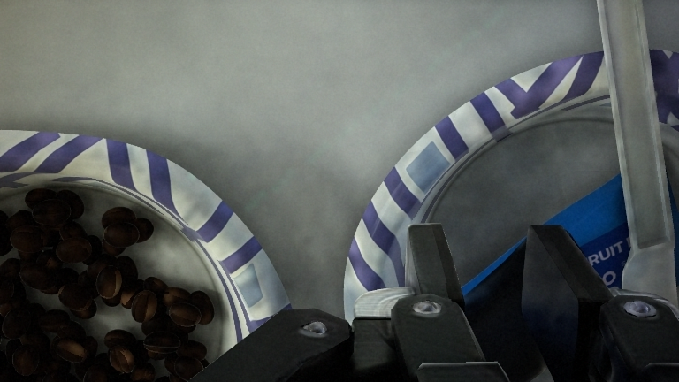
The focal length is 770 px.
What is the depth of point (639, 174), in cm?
21.1
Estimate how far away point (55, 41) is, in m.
0.23
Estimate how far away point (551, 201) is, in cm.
24.6
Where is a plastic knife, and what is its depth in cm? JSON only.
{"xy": [645, 180], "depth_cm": 21.2}
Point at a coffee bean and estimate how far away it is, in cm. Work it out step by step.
Position in the image: (80, 349)
Endpoints: (54, 337), (97, 347)
Size in the image = √((97 − 54)² + (347 − 337)²) = 44 px
Physical size ≈ 1.5 cm
Distance = focal length × physical size ÷ size in the image = 770 × 1.5 ÷ 44 = 26.2 cm
